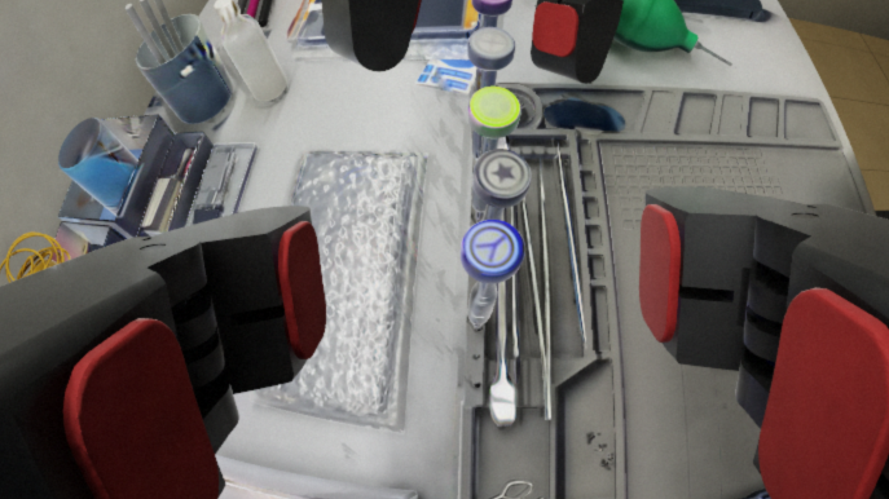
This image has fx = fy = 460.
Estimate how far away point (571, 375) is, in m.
0.224
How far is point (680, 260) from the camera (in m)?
0.100
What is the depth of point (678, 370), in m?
0.229
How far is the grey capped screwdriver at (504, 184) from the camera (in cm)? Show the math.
Physical size ≈ 1.8 cm
Edge pixels: (472, 184), (529, 184)
Size in the image = 529 − 472 = 57 px
Depth = focal length × physical size / size in the image = 460 × 1.8 / 57 = 14.5 cm
